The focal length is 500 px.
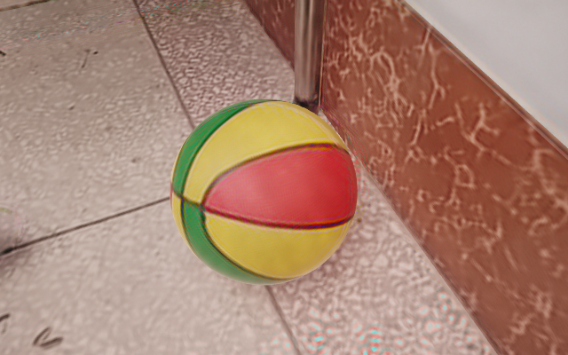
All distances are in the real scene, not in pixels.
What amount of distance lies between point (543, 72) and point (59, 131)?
2.150 feet

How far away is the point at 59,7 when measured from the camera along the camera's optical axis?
38.36 inches

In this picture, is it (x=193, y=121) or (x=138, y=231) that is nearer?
(x=138, y=231)

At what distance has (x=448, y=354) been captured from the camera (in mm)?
543

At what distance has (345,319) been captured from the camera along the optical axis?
1.860 ft

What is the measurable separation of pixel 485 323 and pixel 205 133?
0.365m

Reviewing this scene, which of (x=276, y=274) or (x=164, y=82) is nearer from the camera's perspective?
(x=276, y=274)

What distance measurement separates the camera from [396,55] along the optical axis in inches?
21.68

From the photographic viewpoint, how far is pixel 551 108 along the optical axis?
388mm

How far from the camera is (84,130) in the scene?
0.757m

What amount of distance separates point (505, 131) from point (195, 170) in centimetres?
28.2

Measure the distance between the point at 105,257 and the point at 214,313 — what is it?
15.8 cm

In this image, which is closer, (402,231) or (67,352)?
(67,352)

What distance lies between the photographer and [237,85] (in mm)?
829

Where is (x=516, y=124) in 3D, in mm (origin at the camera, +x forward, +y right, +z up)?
(417, 195, 44)

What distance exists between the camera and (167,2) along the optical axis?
99.1 cm

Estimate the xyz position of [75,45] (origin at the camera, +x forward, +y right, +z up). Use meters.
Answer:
(0.895, -0.373, 0.236)
